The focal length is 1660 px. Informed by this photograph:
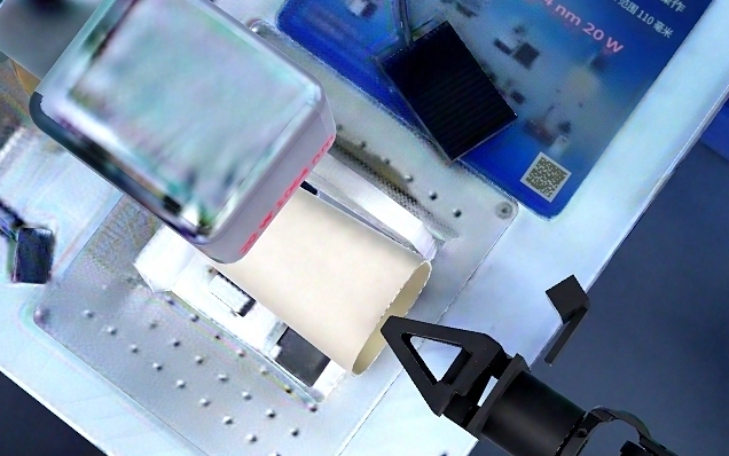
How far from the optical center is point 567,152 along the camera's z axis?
1.370 metres

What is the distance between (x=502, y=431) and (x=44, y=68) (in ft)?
1.530

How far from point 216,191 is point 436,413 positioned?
1.305ft

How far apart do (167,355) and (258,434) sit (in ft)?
0.326

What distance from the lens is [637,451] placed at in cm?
116.2

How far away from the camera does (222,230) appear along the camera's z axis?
827mm

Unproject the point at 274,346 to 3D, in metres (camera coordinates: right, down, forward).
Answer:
(-0.072, 0.095, 1.328)

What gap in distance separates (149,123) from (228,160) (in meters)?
0.045

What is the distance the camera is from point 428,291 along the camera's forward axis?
1358 millimetres

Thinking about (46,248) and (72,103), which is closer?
(72,103)

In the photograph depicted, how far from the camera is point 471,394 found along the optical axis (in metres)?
1.231

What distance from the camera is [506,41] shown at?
4.548 ft

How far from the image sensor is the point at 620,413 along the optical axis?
117.5 cm

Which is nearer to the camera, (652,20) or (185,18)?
(185,18)

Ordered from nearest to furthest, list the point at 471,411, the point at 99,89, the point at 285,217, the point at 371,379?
the point at 99,89
the point at 471,411
the point at 285,217
the point at 371,379

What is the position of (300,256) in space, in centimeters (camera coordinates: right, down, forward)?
(-4.8, 2.1, 125.2)

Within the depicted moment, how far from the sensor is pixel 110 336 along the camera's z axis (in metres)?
1.368
